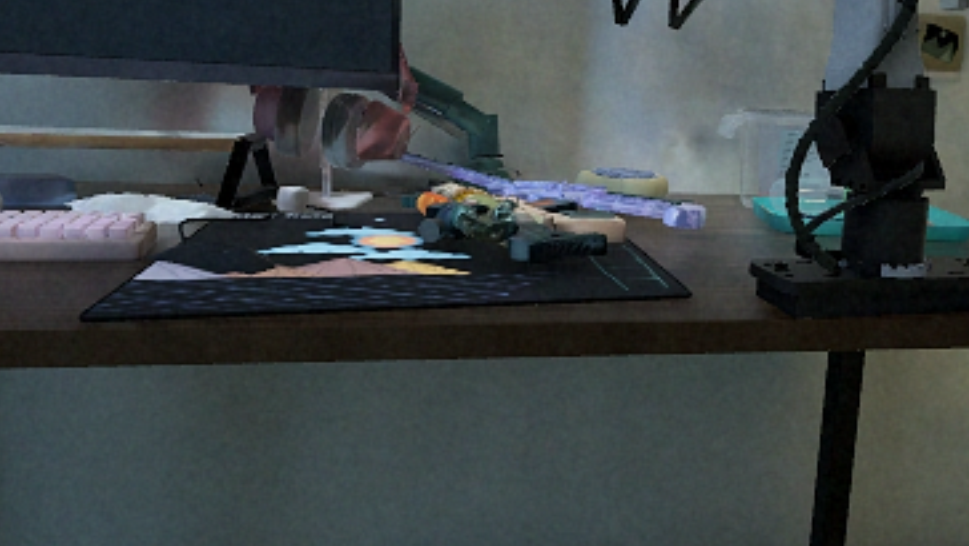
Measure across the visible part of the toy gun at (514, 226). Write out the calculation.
Real size ≈ 19.4 cm
Endpoints: (420, 212), (622, 243)
Size in the image = √((622 − 420)² + (243 − 212)²) = 204 px
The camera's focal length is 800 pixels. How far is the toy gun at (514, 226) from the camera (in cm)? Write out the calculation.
Depth = focal length × real size / size in the image = 800 × 19.4 / 204 = 76.1 cm
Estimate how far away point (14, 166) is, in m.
1.039
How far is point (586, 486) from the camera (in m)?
1.276
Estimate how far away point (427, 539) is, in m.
1.236
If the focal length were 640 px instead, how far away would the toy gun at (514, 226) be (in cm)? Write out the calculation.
Depth = focal length × real size / size in the image = 640 × 19.4 / 204 = 60.9 cm
